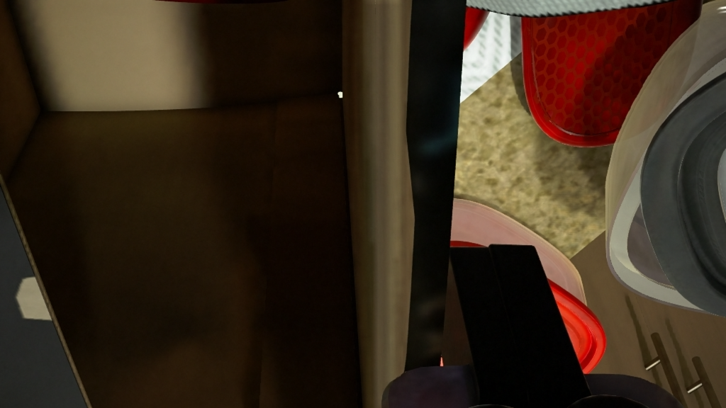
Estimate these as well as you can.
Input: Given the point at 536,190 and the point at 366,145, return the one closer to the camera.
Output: point at 366,145
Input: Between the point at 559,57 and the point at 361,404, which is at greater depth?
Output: point at 559,57
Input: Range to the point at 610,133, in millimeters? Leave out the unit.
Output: 435
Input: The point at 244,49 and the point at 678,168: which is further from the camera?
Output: point at 244,49
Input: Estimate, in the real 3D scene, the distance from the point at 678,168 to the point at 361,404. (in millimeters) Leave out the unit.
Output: 189
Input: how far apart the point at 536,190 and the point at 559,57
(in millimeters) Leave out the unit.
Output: 106
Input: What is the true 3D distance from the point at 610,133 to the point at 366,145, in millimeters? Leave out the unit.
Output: 253
